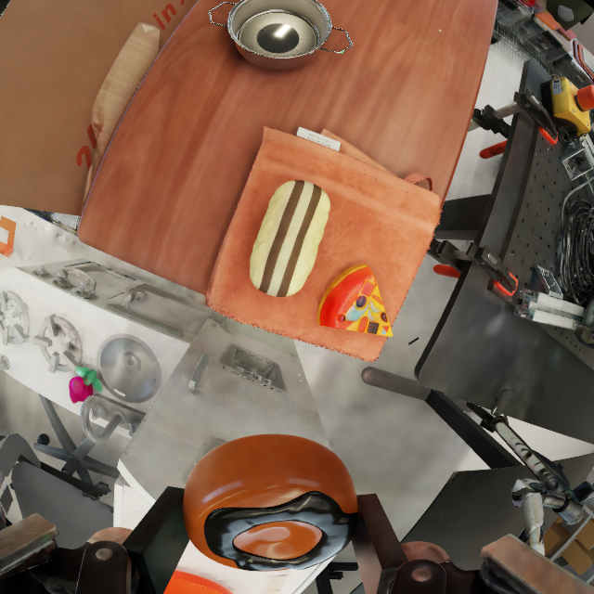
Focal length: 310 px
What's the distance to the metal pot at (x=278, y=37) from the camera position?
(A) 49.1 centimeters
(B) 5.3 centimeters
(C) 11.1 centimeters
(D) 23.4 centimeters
(D) 23.4 centimeters
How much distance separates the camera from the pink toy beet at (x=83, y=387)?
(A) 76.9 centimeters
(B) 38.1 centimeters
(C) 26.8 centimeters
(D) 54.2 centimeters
(D) 54.2 centimeters
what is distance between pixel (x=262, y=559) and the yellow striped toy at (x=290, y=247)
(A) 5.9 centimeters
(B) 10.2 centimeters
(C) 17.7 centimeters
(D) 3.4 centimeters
(C) 17.7 centimeters
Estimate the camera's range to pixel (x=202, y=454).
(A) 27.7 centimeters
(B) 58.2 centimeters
(A) 27.7 centimeters
